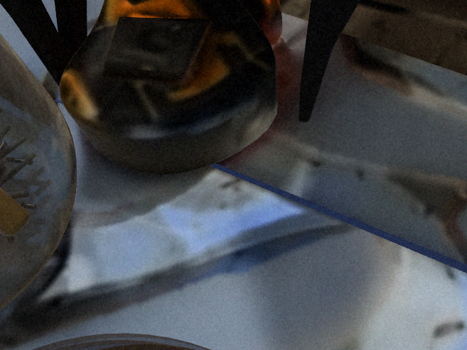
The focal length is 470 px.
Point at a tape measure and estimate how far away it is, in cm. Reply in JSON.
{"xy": [151, 37], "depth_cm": 15.6}
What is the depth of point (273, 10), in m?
0.173
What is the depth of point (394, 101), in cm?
18.2
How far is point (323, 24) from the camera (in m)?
0.131
